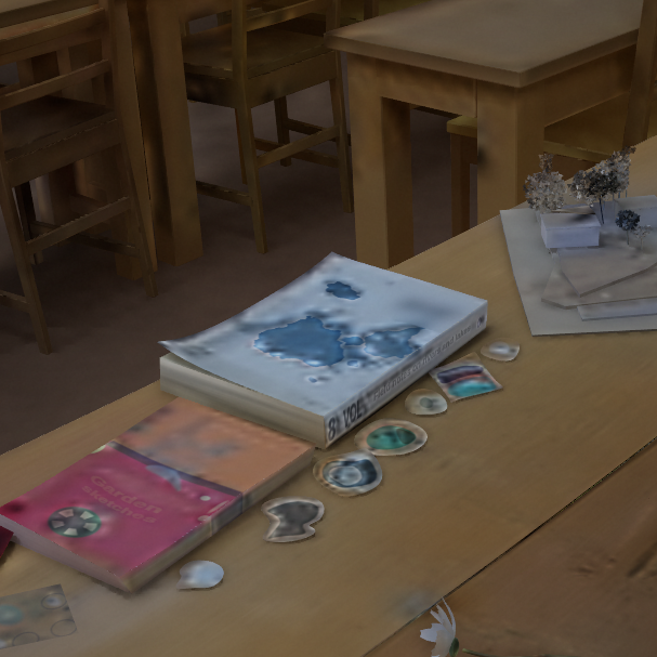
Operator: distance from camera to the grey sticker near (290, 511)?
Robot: 1.1 m.
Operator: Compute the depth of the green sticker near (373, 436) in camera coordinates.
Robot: 1.2 m.
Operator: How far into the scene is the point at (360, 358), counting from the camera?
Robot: 1.3 m.
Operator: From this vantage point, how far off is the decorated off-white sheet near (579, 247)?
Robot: 1.5 m.
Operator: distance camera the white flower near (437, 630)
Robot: 0.9 m.
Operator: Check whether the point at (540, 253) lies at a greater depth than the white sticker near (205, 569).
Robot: Yes.
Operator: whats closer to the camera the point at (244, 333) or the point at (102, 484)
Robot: The point at (102, 484).
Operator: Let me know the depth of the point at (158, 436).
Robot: 1.2 m.
